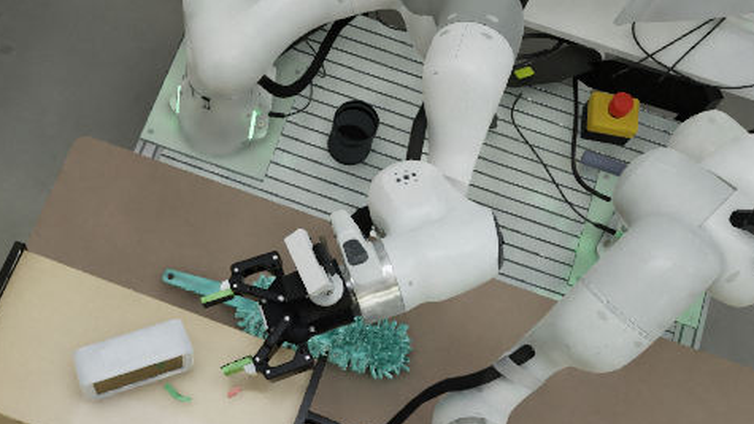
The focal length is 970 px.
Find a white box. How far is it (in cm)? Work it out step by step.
Pixel: (148, 350)
Endpoints: (78, 377), (189, 341)
Apparent span = √((189 - 78)² + (377 - 341)²) = 117 px
Actual span ≈ 13.2 cm
Distance from the camera = focal length × actual span / apparent span = 970 × 13.2 / 117 = 109.4 cm
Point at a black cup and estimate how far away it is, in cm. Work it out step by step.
Pixel: (353, 123)
Endpoints: (342, 163), (362, 101)
Apparent span = √((362 - 342)² + (163 - 101)²) = 65 px
Actual span ≈ 11.9 cm
Distance from the camera = focal length × actual span / apparent span = 970 × 11.9 / 65 = 177.6 cm
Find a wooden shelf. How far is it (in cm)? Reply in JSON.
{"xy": [19, 339], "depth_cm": 116.1}
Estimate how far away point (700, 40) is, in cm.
178.3
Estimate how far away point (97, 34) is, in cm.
266.0
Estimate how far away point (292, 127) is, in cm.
180.2
